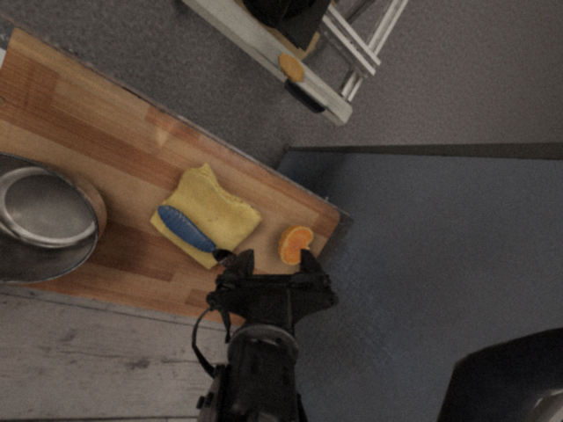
The Euclidean distance from the orange toy food at (299, 239) to point (27, 125) measures 0.305 m.
The camera sees the fork at (183, 222) at a depth of 0.222 m.
Measured in 3D, the distance from the fork at (183, 222) to the yellow napkin at (221, 208) is 0.045 m.
The distance from the camera to point (171, 40) is 0.638 m.
